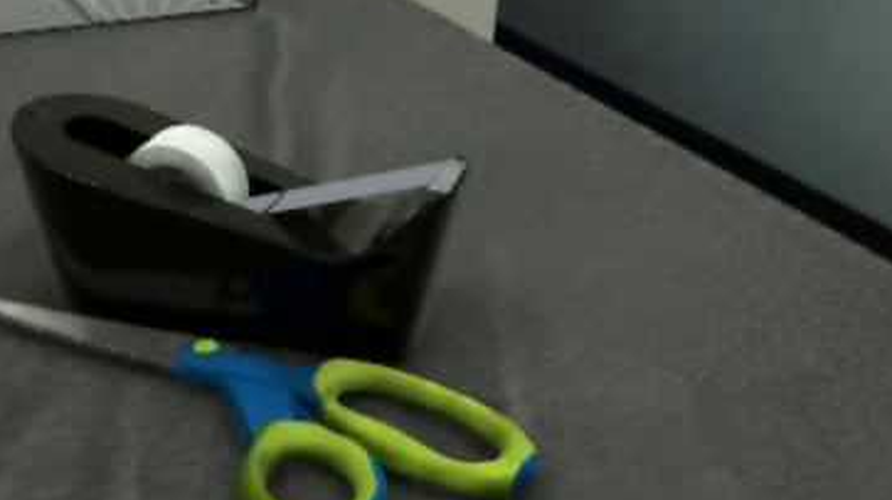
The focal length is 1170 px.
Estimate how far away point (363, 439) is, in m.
0.349
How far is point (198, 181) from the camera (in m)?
0.395
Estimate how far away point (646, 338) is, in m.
0.420
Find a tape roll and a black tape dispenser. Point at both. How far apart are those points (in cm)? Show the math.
Tape roll: pixel (215, 161), depth ≈ 39.6 cm
Black tape dispenser: pixel (373, 306), depth ≈ 38.4 cm
Difference in the image plane ≈ 7.3 cm
Depth difference = 39.6 − 38.4 = 1.2 cm
Straight-line distance = √(difference in the image plane² + depth difference²) = √(7.3² + 1.2²) = 7.4 cm
